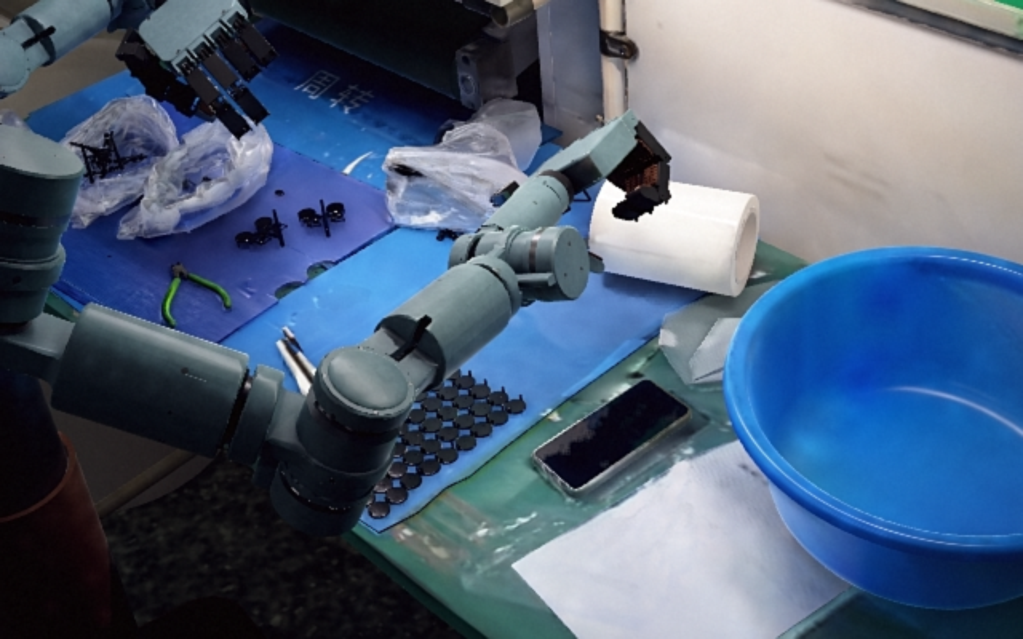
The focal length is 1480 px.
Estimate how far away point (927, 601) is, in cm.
126.4
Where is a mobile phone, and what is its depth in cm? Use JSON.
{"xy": [651, 417], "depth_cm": 150.0}
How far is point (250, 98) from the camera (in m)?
1.652
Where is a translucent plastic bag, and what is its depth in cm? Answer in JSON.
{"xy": [184, 174], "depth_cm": 190.3}
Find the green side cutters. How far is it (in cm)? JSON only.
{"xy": [199, 280], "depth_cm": 173.7}
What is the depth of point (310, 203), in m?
1.860
